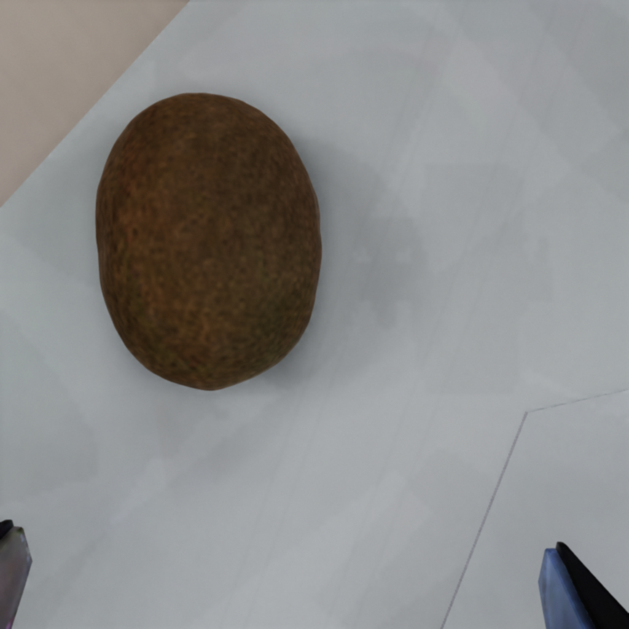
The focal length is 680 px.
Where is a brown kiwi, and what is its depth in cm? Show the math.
Pixel: (181, 213)
Endpoints: (199, 92), (217, 389)
Span in the image = sqrt((217 - 199)^2 + (389 - 92)^2) = 298 px
True span: about 6.8 cm
Depth = focal length * true span / span in the image = 680 * 6.8 / 298 = 15.5 cm
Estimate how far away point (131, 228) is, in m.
0.15
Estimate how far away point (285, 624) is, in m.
0.21
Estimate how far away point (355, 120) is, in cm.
19.1
